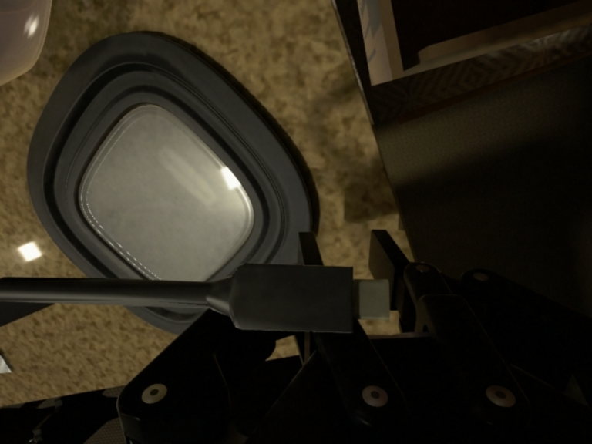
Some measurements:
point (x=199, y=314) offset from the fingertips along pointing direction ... 5.4 cm.
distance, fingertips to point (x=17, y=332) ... 31.2 cm.
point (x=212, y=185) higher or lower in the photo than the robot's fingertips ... Higher.
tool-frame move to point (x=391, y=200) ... 3.3 cm right; 1.6 cm up; 3.0 cm forward.
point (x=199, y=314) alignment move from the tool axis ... 8.7 cm left; 7.4 cm down.
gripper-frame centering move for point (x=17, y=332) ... 26.2 cm left; 12.8 cm down.
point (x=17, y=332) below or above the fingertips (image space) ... Below.
